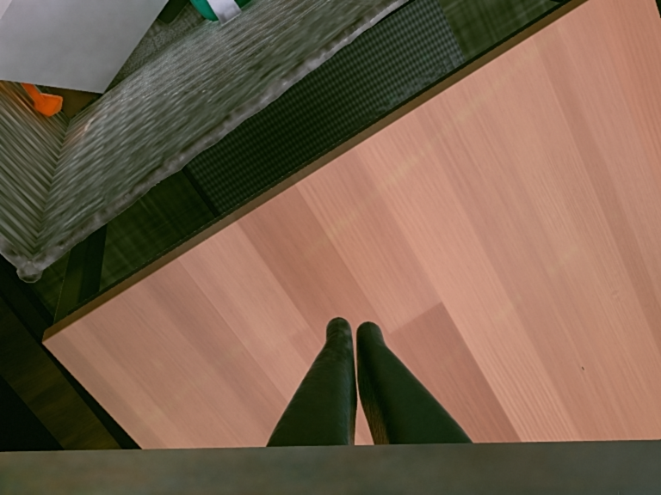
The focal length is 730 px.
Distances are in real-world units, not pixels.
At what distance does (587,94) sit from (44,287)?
0.728m

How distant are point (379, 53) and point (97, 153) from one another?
0.307 metres

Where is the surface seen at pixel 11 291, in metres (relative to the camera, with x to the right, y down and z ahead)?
(-0.353, 0.049, 0.810)

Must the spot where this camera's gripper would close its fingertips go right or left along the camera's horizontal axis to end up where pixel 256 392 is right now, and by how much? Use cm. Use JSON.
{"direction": "left", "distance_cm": 5.9}

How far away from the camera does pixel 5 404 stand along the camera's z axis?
798 millimetres

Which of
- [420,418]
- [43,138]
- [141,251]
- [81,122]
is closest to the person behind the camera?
[420,418]

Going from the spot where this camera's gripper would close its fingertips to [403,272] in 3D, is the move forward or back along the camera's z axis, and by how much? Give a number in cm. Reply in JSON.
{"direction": "forward", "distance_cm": 31.0}

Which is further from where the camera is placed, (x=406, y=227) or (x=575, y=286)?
(x=575, y=286)

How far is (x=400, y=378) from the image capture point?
163 mm

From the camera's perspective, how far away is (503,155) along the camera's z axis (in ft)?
1.601

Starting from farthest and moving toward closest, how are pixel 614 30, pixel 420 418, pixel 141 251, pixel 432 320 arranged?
1. pixel 141 251
2. pixel 432 320
3. pixel 614 30
4. pixel 420 418

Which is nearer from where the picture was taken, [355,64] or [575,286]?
[575,286]

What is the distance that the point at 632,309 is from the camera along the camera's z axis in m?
0.566

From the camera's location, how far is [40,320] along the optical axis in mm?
830

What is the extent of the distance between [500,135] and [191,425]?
0.955 ft

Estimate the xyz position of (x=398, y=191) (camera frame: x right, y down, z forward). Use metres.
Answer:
(0.045, -0.037, 0.481)

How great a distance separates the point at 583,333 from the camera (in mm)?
563

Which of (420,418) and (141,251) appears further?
(141,251)

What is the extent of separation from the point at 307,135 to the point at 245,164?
74 millimetres

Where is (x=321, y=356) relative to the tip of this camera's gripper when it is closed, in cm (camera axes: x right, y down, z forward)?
(-0.9, -0.4, -2.5)

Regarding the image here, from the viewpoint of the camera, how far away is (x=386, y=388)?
0.160m

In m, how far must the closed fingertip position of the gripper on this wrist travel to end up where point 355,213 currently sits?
0.289

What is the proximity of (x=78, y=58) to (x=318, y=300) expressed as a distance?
1.418 ft

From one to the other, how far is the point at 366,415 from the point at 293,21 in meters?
0.516

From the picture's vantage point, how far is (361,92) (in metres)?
0.786

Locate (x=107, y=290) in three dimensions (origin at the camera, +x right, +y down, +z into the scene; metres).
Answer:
(-0.149, 0.029, 0.490)

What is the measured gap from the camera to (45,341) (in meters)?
0.465
